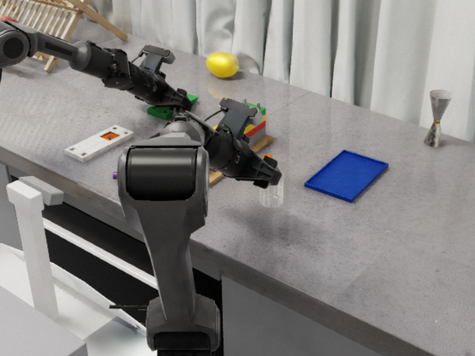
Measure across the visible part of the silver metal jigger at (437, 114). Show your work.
Actual size ≈ 12.1 cm
Opposite edges: (434, 147), (441, 89)
Size in the image = sqrt((441 - 434)^2 + (147 - 89)^2) = 58 px
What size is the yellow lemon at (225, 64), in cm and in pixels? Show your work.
Actual size ≈ 8.1 cm
Opposite edges: (206, 64), (238, 64)
Size in the image = 238 - 206 = 32 px
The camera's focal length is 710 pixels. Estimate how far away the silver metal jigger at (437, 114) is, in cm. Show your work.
Distance = focal length * actual size / size in the image = 710 * 12.1 / 58 = 148.1 cm
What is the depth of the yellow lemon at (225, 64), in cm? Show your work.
Distance = focal length * actual size / size in the image = 710 * 8.1 / 32 = 179.7 cm
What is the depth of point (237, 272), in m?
1.179
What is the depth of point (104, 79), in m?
1.417
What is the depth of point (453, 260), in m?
1.175
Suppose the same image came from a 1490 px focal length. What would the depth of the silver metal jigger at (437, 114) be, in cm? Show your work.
Distance = focal length * actual size / size in the image = 1490 * 12.1 / 58 = 310.8 cm
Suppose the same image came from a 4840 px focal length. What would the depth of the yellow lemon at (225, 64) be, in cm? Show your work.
Distance = focal length * actual size / size in the image = 4840 * 8.1 / 32 = 1225.1 cm
